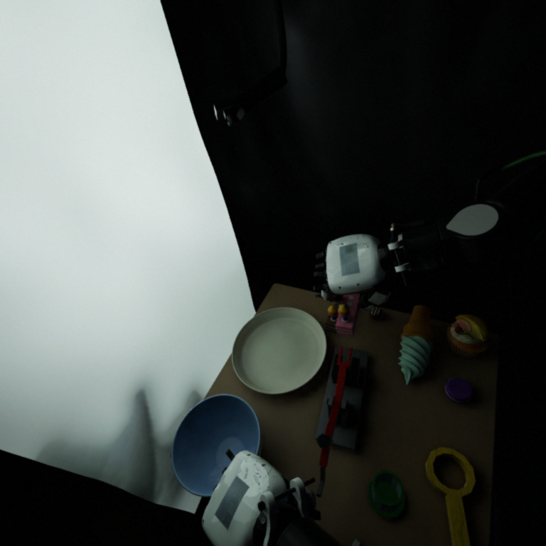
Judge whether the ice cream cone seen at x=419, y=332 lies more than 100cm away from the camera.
no
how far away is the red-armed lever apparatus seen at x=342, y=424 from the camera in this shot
It's roughly 51.0cm from the lens.
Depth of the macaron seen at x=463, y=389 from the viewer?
The depth is 50.8cm.
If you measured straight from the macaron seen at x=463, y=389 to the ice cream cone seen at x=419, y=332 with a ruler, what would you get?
roughly 10.9cm
